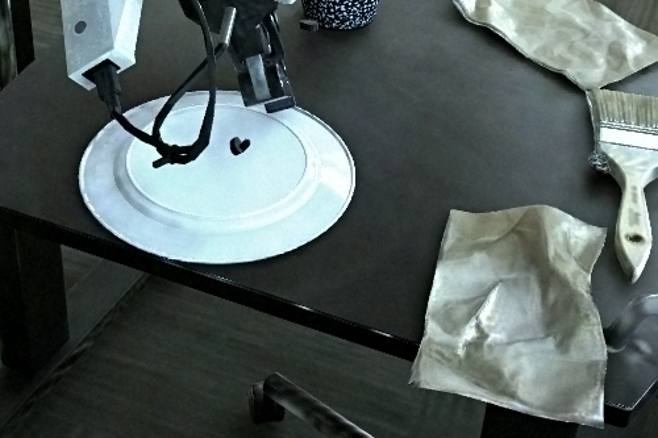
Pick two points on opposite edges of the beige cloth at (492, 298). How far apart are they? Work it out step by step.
Physical size: about 10.0 cm
Opposite edges: (433, 285), (601, 324)
Apparent size = sqrt((601 - 433)^2 + (324 - 285)^2) = 172 px
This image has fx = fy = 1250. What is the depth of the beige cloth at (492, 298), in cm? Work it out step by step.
Depth = focal length * physical size / apparent size = 1250 * 10.0 / 172 = 72.7 cm
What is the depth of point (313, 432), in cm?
157.6
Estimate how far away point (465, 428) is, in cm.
158.1
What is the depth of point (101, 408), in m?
1.608
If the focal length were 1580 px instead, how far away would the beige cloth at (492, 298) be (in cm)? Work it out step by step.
Depth = focal length * physical size / apparent size = 1580 * 10.0 / 172 = 91.9 cm
